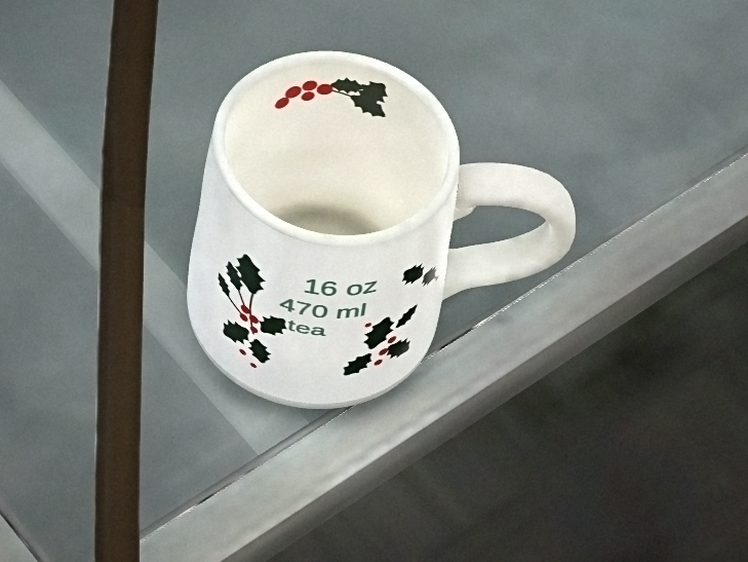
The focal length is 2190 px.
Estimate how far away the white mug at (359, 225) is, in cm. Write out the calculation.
True size ≈ 13.1 cm
Opposite edges: (244, 388), (444, 107)
Size in the image = √((444 − 244)² + (388 − 107)²) = 345 px
Distance from the camera = focal length × true size / size in the image = 2190 × 13.1 / 345 = 83.2 cm
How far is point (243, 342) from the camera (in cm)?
81.5
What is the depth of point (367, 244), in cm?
75.8
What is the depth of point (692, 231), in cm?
90.9
